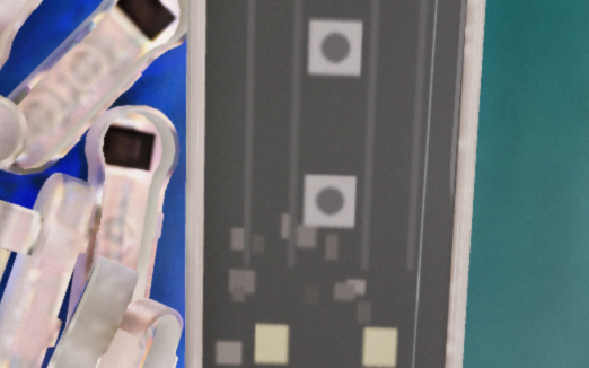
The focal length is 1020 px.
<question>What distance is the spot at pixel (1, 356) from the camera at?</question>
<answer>~0.196 m.</answer>
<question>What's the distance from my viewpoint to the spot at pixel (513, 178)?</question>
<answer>~0.280 m.</answer>
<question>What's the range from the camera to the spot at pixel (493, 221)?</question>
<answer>~0.277 m.</answer>
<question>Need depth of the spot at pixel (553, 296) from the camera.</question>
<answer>~0.288 m.</answer>
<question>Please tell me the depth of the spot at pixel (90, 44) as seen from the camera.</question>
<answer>~0.217 m.</answer>
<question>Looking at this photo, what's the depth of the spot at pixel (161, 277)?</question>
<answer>~0.222 m.</answer>
